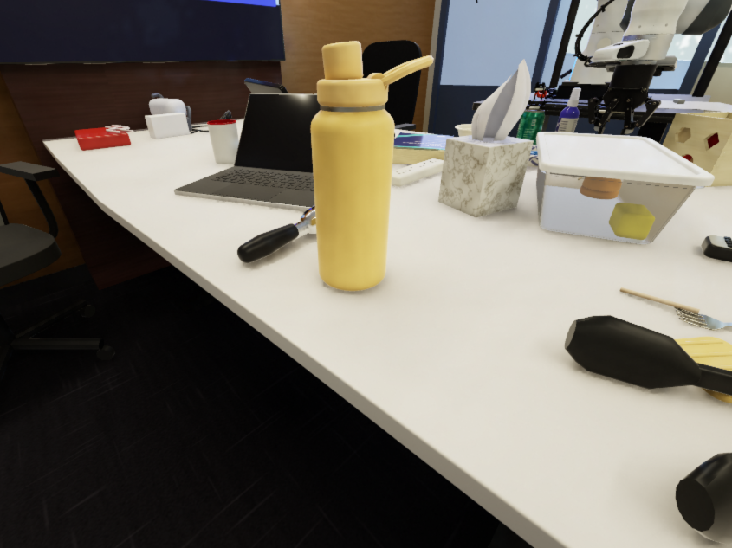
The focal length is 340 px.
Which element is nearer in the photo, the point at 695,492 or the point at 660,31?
the point at 695,492

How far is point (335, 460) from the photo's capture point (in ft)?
3.228

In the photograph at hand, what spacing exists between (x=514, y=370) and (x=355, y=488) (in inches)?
31.16

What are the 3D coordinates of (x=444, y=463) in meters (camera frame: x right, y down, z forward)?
(0.055, 0.136, 0.253)

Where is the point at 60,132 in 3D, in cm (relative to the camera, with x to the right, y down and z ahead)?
(-129.4, -60.2, 130.9)

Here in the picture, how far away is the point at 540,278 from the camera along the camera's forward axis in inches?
17.96

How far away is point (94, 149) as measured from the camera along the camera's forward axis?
1.128m

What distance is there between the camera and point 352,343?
341mm

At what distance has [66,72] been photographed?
125.5 cm

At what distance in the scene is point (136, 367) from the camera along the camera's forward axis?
123.3 centimetres

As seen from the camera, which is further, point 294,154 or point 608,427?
point 294,154

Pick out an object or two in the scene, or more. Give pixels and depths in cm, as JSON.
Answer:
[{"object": "yellow water bottle", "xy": [365, 193], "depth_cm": 34.9}, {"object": "plastic container", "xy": [558, 199], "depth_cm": 54.1}, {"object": "tissue box", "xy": [477, 167], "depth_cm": 59.2}]

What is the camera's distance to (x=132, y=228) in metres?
0.588

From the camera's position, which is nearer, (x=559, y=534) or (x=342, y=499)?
(x=559, y=534)

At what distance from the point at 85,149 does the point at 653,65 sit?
1654mm

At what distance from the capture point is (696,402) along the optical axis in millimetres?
299

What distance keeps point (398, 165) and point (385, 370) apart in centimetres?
75.4

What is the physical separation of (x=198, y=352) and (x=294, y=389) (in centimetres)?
44.2
